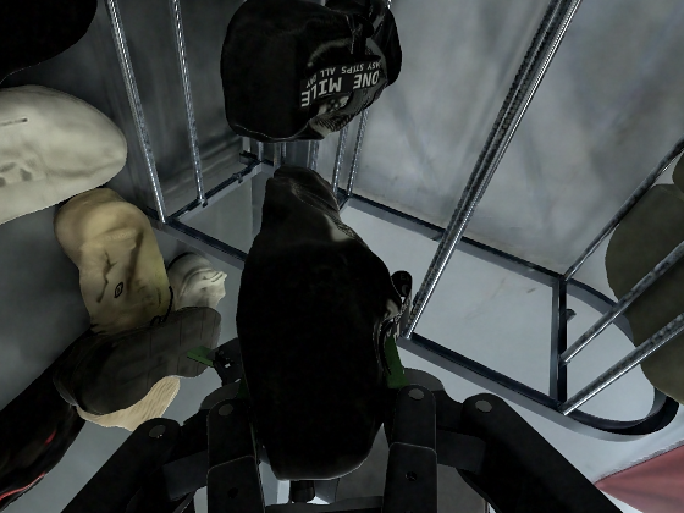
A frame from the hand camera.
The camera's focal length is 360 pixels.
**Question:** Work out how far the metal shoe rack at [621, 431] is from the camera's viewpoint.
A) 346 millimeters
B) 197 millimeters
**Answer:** A

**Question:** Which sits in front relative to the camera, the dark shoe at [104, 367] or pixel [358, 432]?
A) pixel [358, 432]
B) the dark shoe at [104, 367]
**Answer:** A

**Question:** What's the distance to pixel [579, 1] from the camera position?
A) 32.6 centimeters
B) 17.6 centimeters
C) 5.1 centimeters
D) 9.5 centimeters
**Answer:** B

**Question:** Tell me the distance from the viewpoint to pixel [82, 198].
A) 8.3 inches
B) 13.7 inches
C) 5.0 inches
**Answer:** B

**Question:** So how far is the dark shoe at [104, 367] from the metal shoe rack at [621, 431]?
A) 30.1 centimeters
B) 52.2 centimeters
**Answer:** B

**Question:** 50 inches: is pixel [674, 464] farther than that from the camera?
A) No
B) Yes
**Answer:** A

